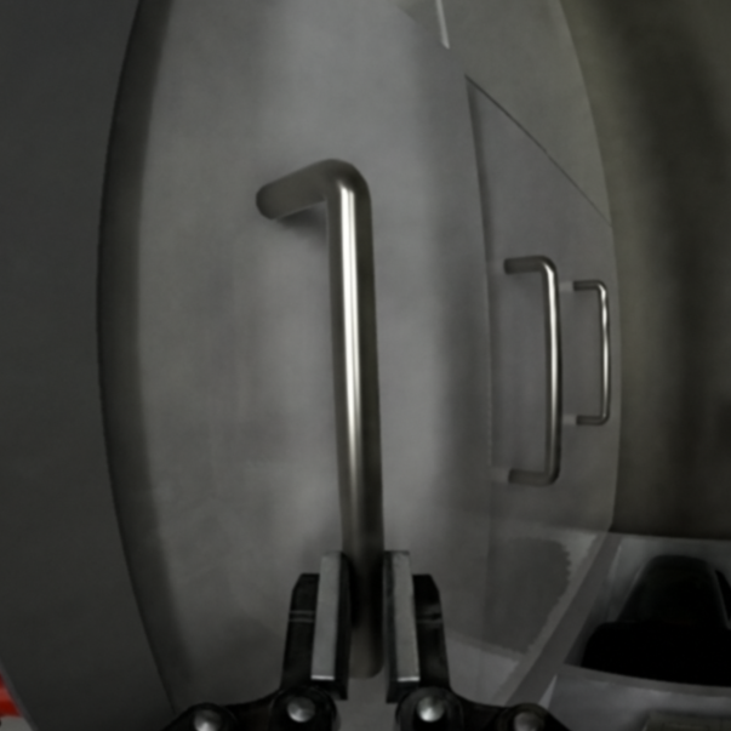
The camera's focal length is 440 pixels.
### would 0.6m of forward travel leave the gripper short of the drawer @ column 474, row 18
no

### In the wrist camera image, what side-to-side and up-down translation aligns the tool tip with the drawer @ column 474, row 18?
The sideways and vertical offset from the gripper's axis to the drawer @ column 474, row 18 is 0.088m right and 0.192m up.

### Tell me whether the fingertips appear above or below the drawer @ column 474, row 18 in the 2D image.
In the 2D image, the fingertips are below the drawer @ column 474, row 18.

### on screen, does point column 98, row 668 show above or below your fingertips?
In the photo, point column 98, row 668 is below the fingertips.

